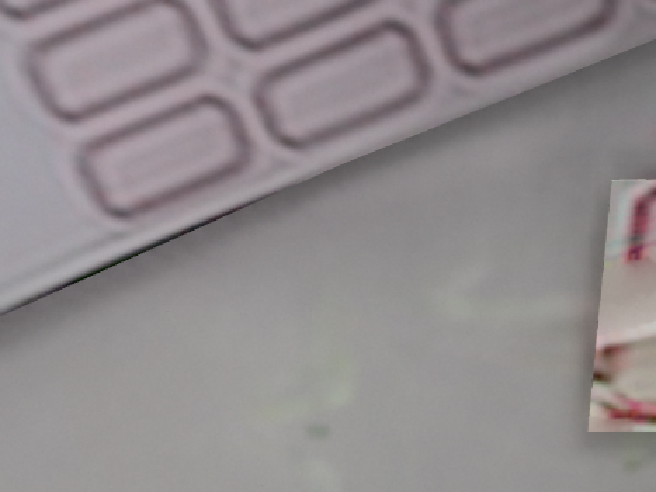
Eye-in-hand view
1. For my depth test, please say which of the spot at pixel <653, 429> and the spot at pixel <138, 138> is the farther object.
the spot at pixel <653, 429>
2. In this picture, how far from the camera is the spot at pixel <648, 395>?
14.9cm
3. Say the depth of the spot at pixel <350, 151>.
13.1cm
